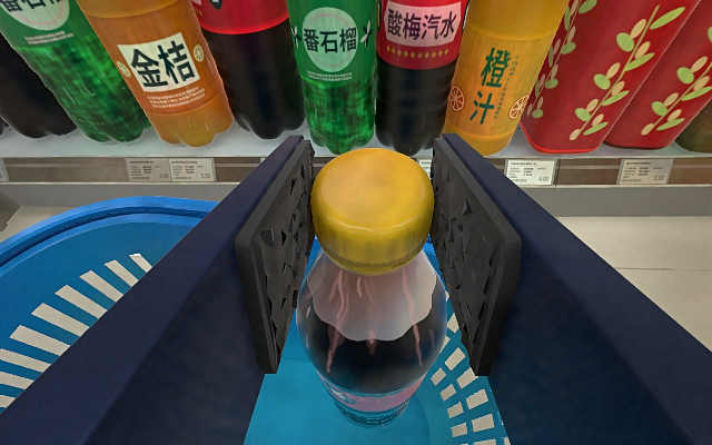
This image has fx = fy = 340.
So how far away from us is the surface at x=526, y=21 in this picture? The camera sees the surface at x=526, y=21 at a depth of 300 mm.
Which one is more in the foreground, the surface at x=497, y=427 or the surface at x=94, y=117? Between the surface at x=497, y=427 and the surface at x=94, y=117, the lens is nearest to the surface at x=497, y=427.
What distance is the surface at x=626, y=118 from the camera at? Looking through the camera, the surface at x=626, y=118 is about 402 mm away.
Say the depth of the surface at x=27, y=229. Looking through the camera, the surface at x=27, y=229 is about 251 mm away.
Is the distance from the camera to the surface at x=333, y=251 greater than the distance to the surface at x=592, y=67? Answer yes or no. No
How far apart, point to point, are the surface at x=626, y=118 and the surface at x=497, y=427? From the surface at x=626, y=118 to the surface at x=497, y=427 it is 384 mm.
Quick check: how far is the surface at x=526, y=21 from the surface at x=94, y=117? In the real scene, the surface at x=526, y=21 and the surface at x=94, y=117 are separated by 504 mm, point to point.
